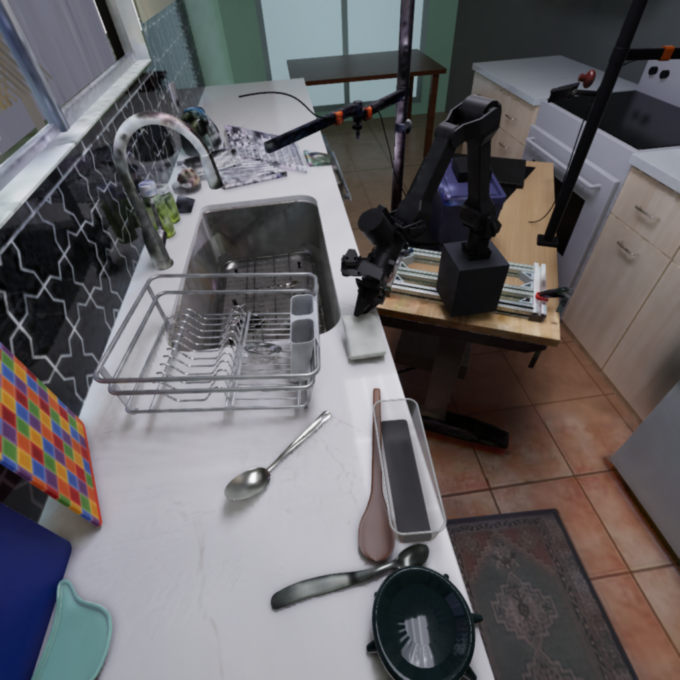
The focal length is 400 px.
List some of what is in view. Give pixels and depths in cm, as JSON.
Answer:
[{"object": "clear plastic tray", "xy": [410, 459], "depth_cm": 69.2}, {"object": "pale sponge", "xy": [358, 345], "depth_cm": 84.6}, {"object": "silver wire dish rack", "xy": [120, 394], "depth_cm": 68.7}, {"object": "teal kitchenware", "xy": [81, 644], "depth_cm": 52.5}, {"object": "dark round dish", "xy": [420, 603], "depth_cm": 52.4}, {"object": "dark metal utensil", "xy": [329, 583], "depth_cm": 56.2}]

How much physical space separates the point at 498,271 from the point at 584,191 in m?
1.127

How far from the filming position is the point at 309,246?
1563mm

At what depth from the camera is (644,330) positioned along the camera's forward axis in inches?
64.27

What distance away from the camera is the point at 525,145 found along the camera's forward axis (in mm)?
2244

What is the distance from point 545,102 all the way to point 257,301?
6.146 feet

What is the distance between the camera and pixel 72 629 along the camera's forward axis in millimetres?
537

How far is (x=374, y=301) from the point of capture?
91.2cm

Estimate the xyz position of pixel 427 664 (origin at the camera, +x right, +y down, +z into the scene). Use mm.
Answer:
(104, 384, 475)

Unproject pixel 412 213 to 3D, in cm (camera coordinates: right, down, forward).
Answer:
(15.6, -27.2, 86.2)

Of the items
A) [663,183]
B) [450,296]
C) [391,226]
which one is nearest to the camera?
[391,226]

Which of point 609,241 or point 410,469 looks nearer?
point 410,469

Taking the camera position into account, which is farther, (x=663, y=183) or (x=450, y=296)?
(x=663, y=183)

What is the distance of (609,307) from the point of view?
1803 mm

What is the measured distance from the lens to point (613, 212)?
1.710 meters

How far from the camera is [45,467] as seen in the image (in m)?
0.553

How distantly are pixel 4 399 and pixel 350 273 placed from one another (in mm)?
649

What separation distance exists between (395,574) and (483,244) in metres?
0.833
